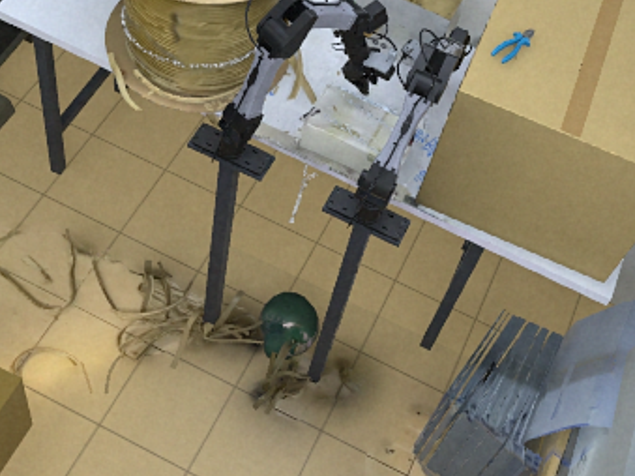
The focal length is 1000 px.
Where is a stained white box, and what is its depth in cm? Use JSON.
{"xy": [315, 124], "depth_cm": 260.5}
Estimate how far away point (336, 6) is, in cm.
236.6
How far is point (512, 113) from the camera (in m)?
2.25
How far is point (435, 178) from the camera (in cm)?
252.9
